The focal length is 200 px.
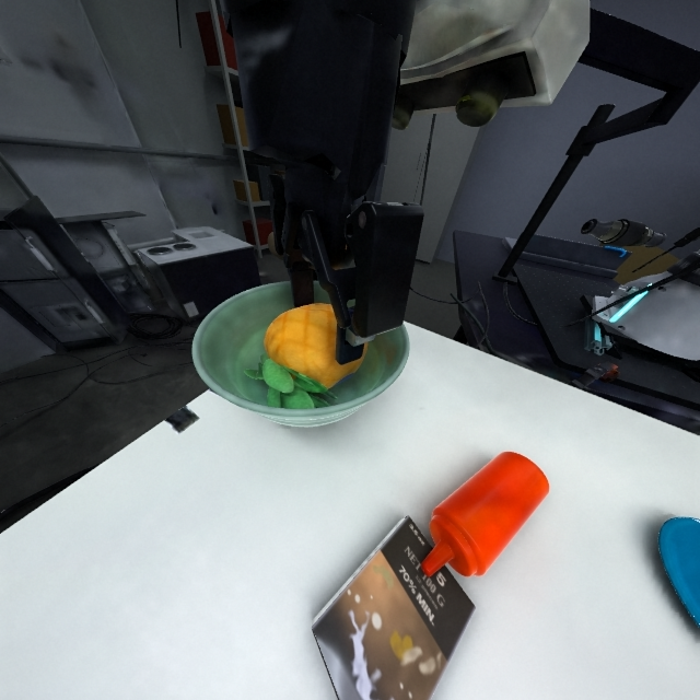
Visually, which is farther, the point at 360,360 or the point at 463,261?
the point at 463,261

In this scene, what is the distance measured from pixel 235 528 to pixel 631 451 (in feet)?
1.236

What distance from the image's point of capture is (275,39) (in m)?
0.068

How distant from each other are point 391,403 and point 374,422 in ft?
0.104

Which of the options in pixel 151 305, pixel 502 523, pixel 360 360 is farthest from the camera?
pixel 151 305

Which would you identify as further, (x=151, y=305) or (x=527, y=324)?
(x=151, y=305)

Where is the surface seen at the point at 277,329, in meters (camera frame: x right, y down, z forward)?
(-0.062, -0.017, 0.173)

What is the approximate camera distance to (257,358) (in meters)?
0.211

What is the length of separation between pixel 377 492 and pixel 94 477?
0.698 ft

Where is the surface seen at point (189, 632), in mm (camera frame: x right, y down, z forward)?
(-85, 149, 107)

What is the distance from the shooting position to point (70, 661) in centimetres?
9.8

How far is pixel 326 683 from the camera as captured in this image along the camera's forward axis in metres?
0.101

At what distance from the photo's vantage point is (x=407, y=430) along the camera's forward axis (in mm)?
203

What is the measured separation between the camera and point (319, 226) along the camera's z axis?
0.369 feet

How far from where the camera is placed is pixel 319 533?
0.141 metres

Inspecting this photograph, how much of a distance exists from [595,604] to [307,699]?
179 millimetres

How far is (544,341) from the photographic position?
42.1 centimetres

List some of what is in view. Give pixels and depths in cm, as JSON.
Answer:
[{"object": "red toy squeeze bottle", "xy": [490, 512], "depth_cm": 12.7}]
